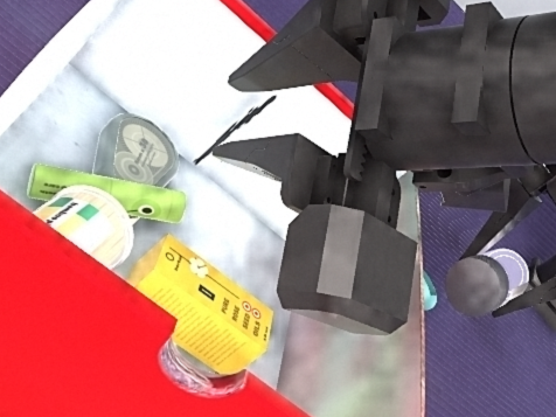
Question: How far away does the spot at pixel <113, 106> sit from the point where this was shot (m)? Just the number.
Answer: 0.526

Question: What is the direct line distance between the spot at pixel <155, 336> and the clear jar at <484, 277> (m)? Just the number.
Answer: 0.296

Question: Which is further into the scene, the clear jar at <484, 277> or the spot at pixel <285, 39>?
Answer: clear jar at <484, 277>

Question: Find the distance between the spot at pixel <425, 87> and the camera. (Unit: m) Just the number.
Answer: 0.305

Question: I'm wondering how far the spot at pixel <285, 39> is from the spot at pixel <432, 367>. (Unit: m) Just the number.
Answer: 0.332

